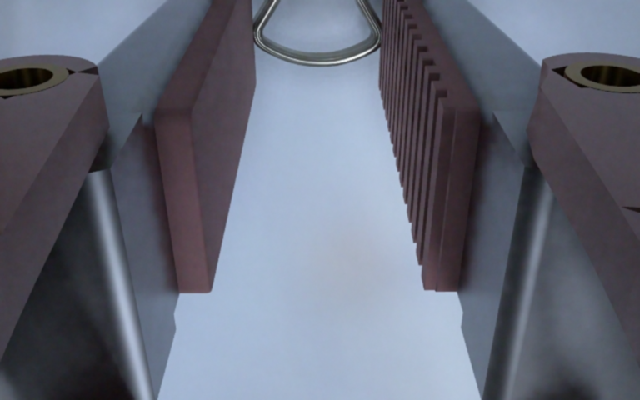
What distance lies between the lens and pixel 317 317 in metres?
0.154

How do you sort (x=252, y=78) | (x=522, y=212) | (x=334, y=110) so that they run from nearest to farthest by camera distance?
1. (x=522, y=212)
2. (x=252, y=78)
3. (x=334, y=110)

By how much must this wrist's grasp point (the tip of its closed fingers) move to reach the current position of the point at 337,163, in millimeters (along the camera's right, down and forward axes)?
(4, 20, 29)

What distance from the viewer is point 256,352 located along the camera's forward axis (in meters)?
0.161

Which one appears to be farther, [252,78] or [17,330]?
[252,78]

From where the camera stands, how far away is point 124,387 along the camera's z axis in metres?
0.051

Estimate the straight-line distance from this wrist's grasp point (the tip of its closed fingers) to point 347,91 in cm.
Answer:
2.2

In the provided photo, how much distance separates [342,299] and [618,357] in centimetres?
10.4

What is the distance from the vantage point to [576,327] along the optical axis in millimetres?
48

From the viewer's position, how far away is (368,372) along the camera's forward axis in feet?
0.536

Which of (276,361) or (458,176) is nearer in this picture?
(458,176)

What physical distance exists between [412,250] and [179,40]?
0.292 ft

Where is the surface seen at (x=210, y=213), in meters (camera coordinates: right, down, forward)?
(-0.011, 0.001, 0.062)

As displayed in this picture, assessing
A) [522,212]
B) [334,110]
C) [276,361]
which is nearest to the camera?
[522,212]

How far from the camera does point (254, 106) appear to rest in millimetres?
127

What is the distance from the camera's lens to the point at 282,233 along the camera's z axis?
0.467 feet

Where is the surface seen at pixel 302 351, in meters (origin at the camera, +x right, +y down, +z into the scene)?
(-0.004, 0.038, 0.160)

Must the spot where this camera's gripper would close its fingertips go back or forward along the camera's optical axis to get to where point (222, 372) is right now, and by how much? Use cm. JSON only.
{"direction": "forward", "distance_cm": 6.0}

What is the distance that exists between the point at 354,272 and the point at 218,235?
0.273ft

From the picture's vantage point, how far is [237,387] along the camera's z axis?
0.167m

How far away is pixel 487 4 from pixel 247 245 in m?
0.071

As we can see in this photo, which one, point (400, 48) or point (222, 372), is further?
point (222, 372)

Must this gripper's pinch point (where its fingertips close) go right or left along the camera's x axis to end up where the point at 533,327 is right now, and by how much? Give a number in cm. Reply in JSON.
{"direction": "right", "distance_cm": 1.6}

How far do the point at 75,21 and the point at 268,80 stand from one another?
0.122 feet

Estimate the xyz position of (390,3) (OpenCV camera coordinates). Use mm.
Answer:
(10, -28, 93)

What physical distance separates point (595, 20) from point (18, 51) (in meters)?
0.108

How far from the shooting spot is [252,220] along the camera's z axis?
14.1 centimetres
